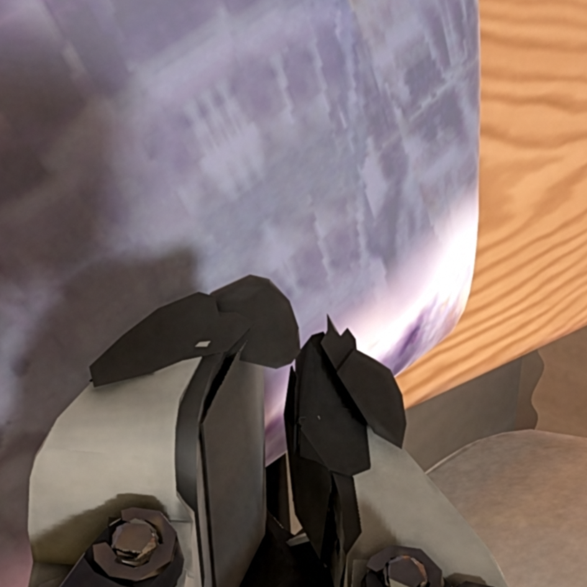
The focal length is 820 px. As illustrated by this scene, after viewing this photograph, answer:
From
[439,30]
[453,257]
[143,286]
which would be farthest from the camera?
[453,257]

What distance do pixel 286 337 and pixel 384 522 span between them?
0.028 meters

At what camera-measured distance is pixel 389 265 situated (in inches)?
8.20

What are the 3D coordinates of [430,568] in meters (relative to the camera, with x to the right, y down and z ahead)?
(0.016, 0.031, 0.095)

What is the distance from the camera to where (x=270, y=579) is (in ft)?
0.439

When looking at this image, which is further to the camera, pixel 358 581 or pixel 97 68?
pixel 97 68

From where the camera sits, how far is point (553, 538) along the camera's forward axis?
1.003 feet

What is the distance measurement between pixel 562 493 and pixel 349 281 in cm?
18.2

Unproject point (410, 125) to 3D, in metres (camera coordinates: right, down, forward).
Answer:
(0.028, -0.040, 0.198)

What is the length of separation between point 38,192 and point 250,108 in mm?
47

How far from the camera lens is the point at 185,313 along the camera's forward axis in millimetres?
107

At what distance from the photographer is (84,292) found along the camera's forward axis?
0.499 feet

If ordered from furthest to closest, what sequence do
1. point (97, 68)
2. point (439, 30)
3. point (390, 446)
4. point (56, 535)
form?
point (439, 30)
point (97, 68)
point (390, 446)
point (56, 535)

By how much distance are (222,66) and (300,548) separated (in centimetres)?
60.0

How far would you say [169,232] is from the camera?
6.29 inches

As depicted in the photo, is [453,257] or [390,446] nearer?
[390,446]

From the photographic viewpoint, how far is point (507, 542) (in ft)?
1.023

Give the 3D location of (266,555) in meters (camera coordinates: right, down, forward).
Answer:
(-0.005, 0.043, 0.136)

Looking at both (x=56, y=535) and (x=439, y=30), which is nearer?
(x=56, y=535)

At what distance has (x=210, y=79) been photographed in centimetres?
15.5

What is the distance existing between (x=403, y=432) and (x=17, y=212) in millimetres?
74

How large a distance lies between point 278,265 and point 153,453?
0.092 metres

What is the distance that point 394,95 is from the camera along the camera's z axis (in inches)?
7.51
